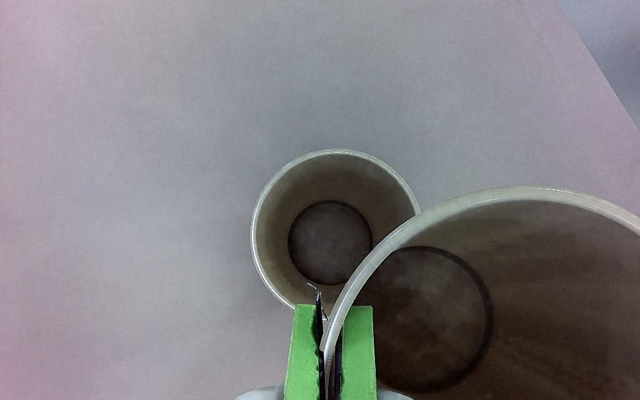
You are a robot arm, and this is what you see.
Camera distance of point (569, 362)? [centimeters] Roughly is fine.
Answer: ~22 centimeters
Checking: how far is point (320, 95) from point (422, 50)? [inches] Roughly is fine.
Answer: ~3 inches
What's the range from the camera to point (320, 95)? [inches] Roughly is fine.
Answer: ~21 inches
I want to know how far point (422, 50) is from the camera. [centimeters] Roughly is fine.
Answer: ~53 centimeters
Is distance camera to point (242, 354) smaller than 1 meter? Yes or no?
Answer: yes
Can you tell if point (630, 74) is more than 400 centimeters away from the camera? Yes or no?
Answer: no
